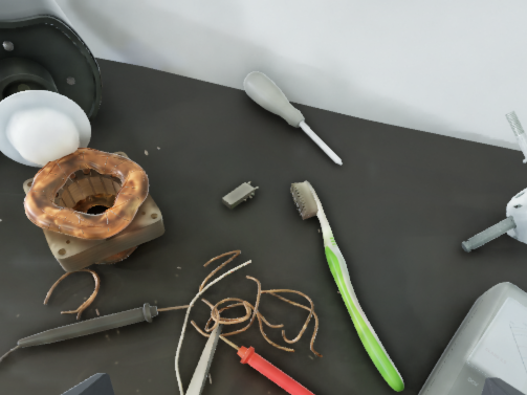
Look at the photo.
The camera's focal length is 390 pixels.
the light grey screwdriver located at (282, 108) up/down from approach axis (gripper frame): up 3.1 centimetres
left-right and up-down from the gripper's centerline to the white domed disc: left 18.6 centimetres; up 3.5 centimetres
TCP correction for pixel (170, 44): left 13.7 centimetres; up 8.8 centimetres
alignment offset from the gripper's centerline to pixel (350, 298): right 4.0 centimetres; down 9.0 centimetres
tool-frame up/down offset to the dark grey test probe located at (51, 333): down 8.7 centimetres
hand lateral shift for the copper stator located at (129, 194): left 12.1 centimetres
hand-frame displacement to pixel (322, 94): right 2.3 centimetres; up 3.9 centimetres; forward 39.3 centimetres
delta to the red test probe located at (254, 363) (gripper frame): left 3.1 centimetres; down 11.1 centimetres; forward 13.1 centimetres
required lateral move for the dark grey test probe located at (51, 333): left
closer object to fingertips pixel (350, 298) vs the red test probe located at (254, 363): the red test probe located at (254, 363)
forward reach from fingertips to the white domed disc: 18.9 centimetres
